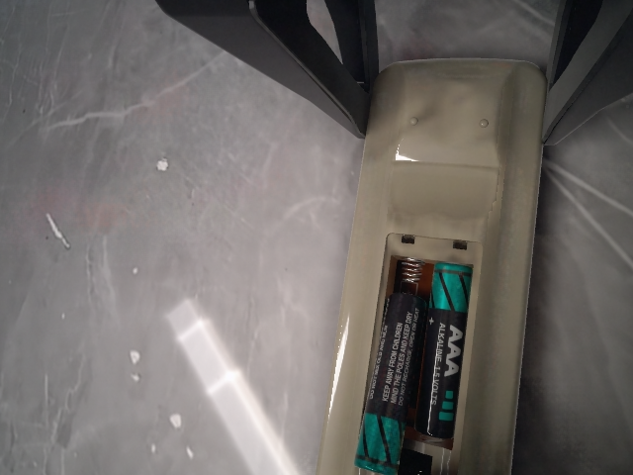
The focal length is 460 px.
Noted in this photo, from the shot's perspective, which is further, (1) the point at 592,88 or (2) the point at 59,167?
(2) the point at 59,167

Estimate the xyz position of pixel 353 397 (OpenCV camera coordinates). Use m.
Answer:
(0.010, 0.042, 0.122)

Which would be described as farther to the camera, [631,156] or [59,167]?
[59,167]

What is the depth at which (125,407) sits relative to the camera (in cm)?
16.5

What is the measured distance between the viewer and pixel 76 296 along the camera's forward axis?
0.180 meters

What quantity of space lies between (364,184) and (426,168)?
19 mm

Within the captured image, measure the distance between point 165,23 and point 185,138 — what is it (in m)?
0.052

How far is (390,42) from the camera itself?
157 millimetres

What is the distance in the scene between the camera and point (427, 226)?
119mm

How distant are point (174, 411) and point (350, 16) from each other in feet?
0.444

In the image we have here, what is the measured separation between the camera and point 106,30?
7.83 inches

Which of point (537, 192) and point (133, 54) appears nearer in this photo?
point (537, 192)

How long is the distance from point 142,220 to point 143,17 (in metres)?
0.086

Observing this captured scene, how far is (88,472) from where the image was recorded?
0.542 ft

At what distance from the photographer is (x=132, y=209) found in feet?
0.587

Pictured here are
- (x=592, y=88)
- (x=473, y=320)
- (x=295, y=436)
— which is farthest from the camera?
(x=295, y=436)

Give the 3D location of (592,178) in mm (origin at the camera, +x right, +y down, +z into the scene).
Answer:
(79, -17, 130)

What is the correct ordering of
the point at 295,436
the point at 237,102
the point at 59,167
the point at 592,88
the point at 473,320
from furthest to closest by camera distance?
the point at 59,167 > the point at 237,102 > the point at 295,436 > the point at 473,320 > the point at 592,88

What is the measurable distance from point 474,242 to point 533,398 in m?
0.048

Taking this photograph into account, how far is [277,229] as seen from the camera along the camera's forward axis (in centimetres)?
15.8

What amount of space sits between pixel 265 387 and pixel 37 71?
17.0cm

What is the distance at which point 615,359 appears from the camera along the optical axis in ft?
0.395

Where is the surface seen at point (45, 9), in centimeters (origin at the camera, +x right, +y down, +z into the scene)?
(-12.1, -10.2, 21.3)
